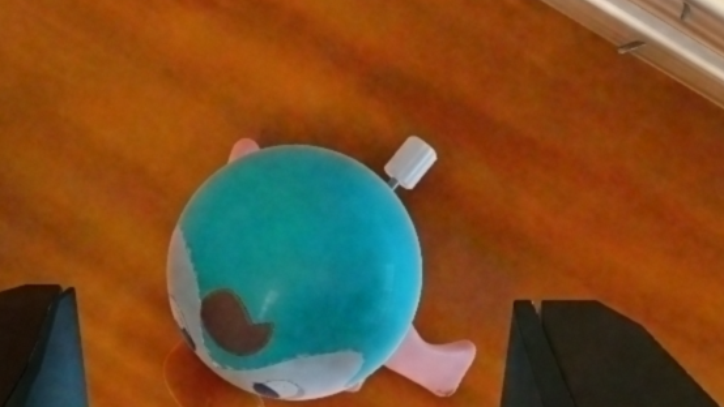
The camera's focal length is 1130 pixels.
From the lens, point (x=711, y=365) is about 0.21 metres away.
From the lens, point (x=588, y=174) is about 0.21 metres away.
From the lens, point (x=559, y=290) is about 0.20 metres away.
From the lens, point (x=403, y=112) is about 0.20 metres away.
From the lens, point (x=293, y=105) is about 0.20 metres away.
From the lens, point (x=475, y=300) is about 0.20 metres away.
